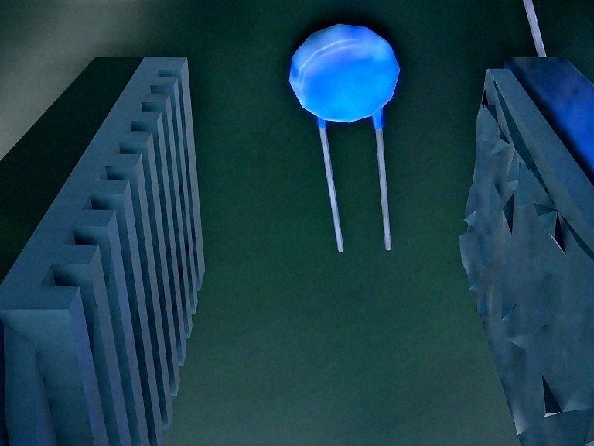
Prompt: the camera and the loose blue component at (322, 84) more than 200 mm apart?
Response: no

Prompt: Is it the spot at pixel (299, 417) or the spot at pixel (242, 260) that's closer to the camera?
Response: the spot at pixel (242, 260)

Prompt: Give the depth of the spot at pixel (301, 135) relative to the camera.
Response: 99 mm

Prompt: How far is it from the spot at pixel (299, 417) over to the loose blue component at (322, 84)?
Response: 83 mm

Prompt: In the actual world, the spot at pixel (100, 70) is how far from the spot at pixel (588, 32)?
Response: 56 mm

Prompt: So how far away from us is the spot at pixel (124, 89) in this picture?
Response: 64 mm

